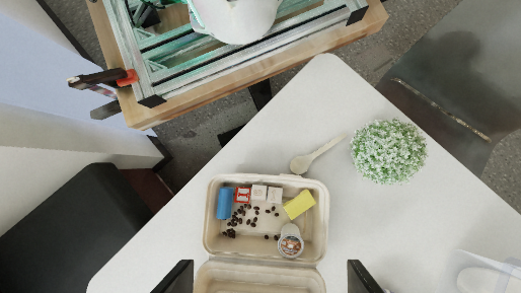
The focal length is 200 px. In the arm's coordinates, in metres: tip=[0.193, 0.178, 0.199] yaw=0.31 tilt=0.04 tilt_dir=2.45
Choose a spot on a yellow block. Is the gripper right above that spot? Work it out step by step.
Yellow block: pixel (302, 206)
Going straight down, the gripper lands at: (278, 194)
Error right in the picture: about 0.048 m
Error up in the picture: about -0.023 m
Picture right, in the arm's axes = (cos(yaw), sin(yaw)) = (cos(0.31), sin(0.31)) = (0.952, 0.305)
Picture up, in the arm's axes = (-sin(yaw), cos(yaw)) = (-0.305, 0.952)
Move = error right * picture right + error up * picture up = 0.048 * (0.952, 0.305) + (-0.023) * (-0.305, 0.952) = (0.053, -0.007) m
New position = tip + move = (0.193, 0.178) + (0.053, -0.007) = (0.246, 0.171) m
Distance to move = sqrt(0.053^2 + (-0.007)^2) = 0.053 m
Lined up (within 0.02 m)? 0.053 >= 0.02, so no
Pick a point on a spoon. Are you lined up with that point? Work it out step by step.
Spoon: pixel (302, 166)
Going straight down, the gripper lands at: (278, 194)
Error right in the picture: about 0.053 m
Error up in the picture: about 0.053 m
Picture right, in the arm's axes = (cos(yaw), sin(yaw)) = (cos(0.31), sin(0.31)) = (0.952, 0.305)
Picture up, in the arm's axes = (-sin(yaw), cos(yaw)) = (-0.305, 0.952)
Move = error right * picture right + error up * picture up = 0.053 * (0.952, 0.305) + 0.053 * (-0.305, 0.952) = (0.034, 0.067) m
New position = tip + move = (0.193, 0.178) + (0.034, 0.067) = (0.227, 0.245) m
Distance to move = sqrt(0.034^2 + 0.067^2) = 0.075 m
Lined up (within 0.02 m)? 0.075 >= 0.02, so no
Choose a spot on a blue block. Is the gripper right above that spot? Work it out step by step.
Blue block: pixel (225, 197)
Going straight down, the gripper lands at: (278, 194)
Error right in the picture: about -0.107 m
Error up in the picture: about -0.007 m
Picture right, in the arm's axes = (cos(yaw), sin(yaw)) = (cos(0.31), sin(0.31)) = (0.952, 0.305)
Picture up, in the arm's axes = (-sin(yaw), cos(yaw)) = (-0.305, 0.952)
Move = error right * picture right + error up * picture up = -0.107 * (0.952, 0.305) + (-0.007) * (-0.305, 0.952) = (-0.100, -0.039) m
New position = tip + move = (0.193, 0.178) + (-0.100, -0.039) = (0.093, 0.139) m
Distance to move = sqrt((-0.100)^2 + (-0.039)^2) = 0.107 m
Lined up (within 0.02 m)? 0.107 >= 0.02, so no
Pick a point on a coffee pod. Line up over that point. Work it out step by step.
Coffee pod: pixel (295, 246)
Going straight down, the gripper lands at: (278, 194)
Error right in the picture: about 0.031 m
Error up in the picture: about -0.092 m
Picture right, in the arm's axes = (cos(yaw), sin(yaw)) = (cos(0.31), sin(0.31)) = (0.952, 0.305)
Picture up, in the arm's axes = (-sin(yaw), cos(yaw)) = (-0.305, 0.952)
Move = error right * picture right + error up * picture up = 0.031 * (0.952, 0.305) + (-0.092) * (-0.305, 0.952) = (0.058, -0.078) m
New position = tip + move = (0.193, 0.178) + (0.058, -0.078) = (0.251, 0.100) m
Distance to move = sqrt(0.058^2 + (-0.078)^2) = 0.097 m
Lined up before the move (within 0.02 m)? 0.097 >= 0.02, so no
